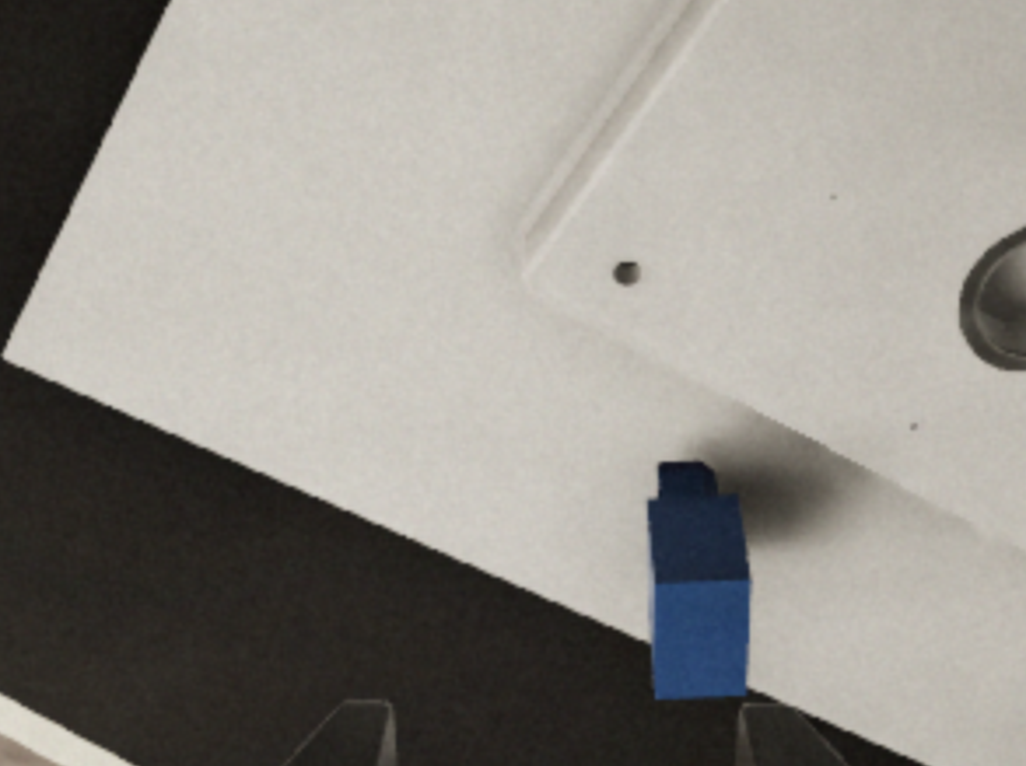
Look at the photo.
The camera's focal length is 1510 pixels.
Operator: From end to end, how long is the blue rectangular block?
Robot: around 32 millimeters
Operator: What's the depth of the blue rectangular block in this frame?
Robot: around 189 millimeters
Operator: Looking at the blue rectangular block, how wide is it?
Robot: around 13 millimeters
